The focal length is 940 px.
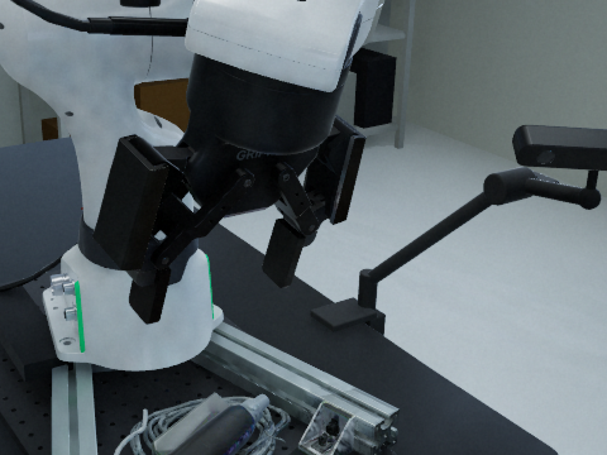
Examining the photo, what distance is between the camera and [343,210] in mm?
540

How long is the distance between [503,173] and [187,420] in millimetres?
431

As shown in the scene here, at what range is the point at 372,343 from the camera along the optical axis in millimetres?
1135

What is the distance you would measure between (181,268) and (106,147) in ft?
0.485

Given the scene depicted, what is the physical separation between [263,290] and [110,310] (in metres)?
0.354

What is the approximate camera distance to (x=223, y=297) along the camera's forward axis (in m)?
1.230

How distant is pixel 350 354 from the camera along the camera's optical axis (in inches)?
43.65

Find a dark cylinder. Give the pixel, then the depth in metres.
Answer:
(199, 437), 0.842 metres

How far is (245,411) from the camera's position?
0.880 metres

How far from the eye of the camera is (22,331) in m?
1.002

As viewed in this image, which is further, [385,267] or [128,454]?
[385,267]

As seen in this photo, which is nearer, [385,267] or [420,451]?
[420,451]

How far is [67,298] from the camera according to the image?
102.9cm

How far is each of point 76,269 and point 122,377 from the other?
143 millimetres

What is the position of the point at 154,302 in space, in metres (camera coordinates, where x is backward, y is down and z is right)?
(-0.485, 0.039, -0.077)

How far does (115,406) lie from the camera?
3.183 ft

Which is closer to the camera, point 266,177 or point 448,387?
point 266,177

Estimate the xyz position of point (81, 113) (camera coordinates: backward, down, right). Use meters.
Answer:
(-0.841, -0.103, -0.199)
